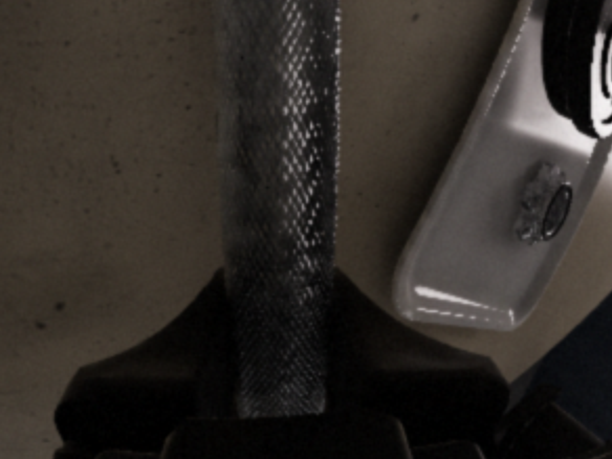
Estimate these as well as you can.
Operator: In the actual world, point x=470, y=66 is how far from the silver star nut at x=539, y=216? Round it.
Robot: ~10 centimeters.
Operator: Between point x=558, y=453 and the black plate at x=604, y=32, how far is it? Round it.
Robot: ~39 centimeters.
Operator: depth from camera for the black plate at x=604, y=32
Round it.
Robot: ~16 centimeters.
